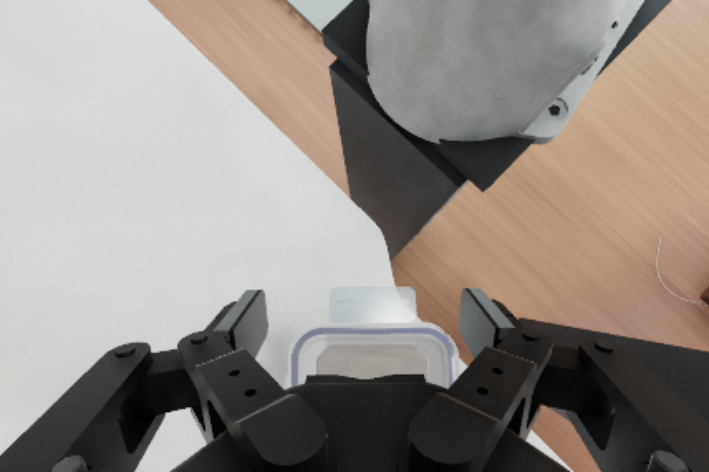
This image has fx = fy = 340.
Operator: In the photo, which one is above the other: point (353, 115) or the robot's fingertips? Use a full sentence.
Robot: In the photo, point (353, 115) is above the robot's fingertips.
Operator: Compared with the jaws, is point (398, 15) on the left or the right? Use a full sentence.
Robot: To bring the tool in line with point (398, 15), nudge it right.
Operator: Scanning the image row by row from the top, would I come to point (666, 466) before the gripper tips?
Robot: No.
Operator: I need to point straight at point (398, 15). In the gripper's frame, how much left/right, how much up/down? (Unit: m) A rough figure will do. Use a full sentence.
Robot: The sideways and vertical offset from the gripper's axis to point (398, 15) is 0.02 metres to the right and 0.14 metres up.
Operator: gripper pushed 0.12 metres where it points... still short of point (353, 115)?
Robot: yes
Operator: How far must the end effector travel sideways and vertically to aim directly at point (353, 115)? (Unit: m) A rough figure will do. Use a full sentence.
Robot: In the wrist camera view, aligning the jaws with point (353, 115) takes a move of 0.01 metres to the left and 0.10 metres up.
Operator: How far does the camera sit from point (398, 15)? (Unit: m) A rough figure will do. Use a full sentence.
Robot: Point (398, 15) lies at roughly 0.19 metres from the camera.
